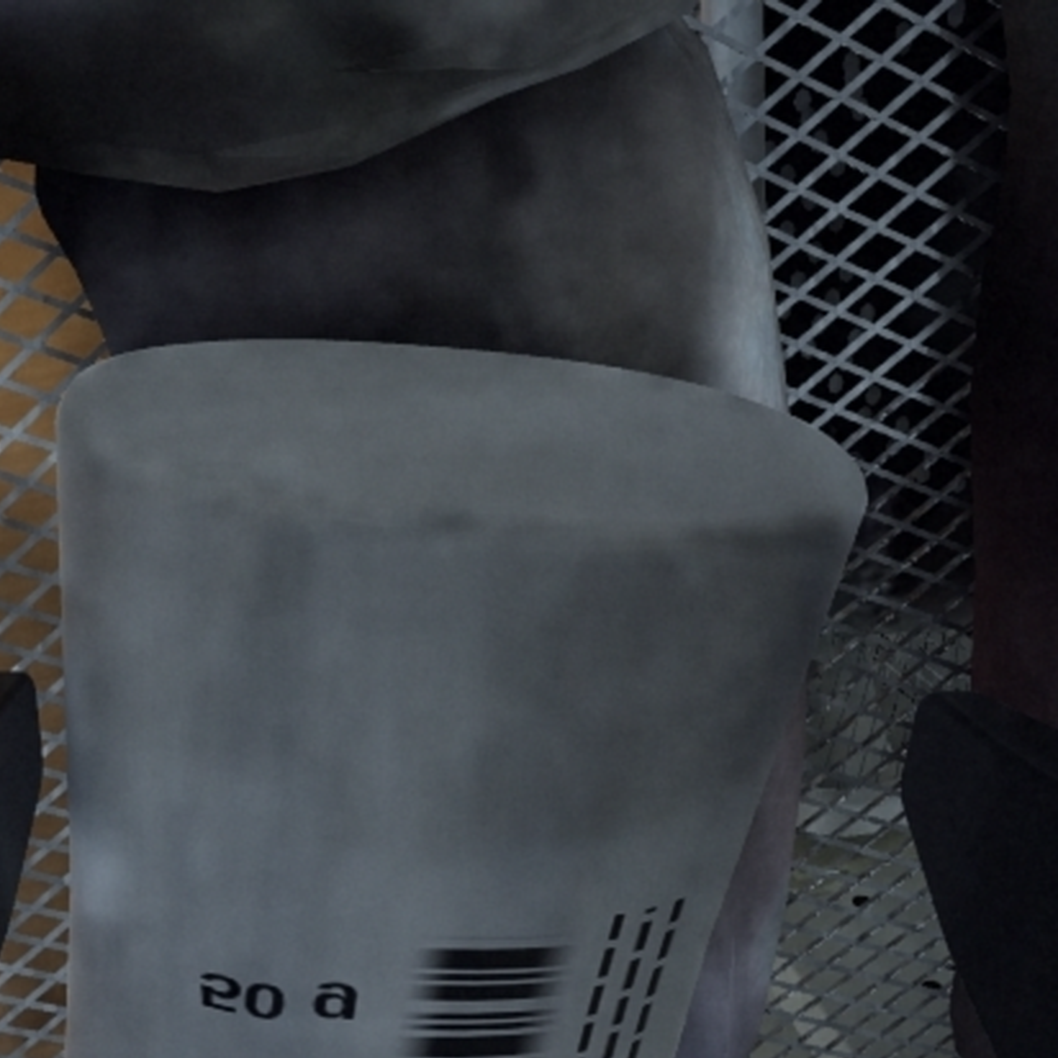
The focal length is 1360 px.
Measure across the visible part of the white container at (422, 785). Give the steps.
True size ≈ 5.2 cm
Endpoints: (67, 785), (765, 785)
Size in pixels = 765 − 67 = 698 px
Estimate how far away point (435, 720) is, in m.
0.09
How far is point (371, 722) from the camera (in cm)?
9.1
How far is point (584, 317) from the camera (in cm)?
12.3
